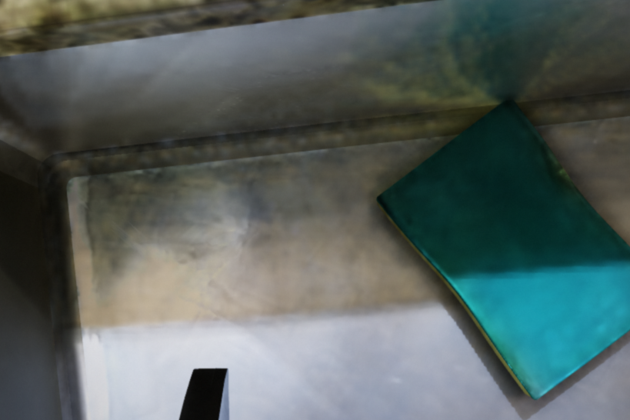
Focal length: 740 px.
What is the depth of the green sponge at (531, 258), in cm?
32.6
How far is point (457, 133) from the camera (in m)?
0.342
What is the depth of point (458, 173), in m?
0.328
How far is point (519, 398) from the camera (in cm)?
34.1
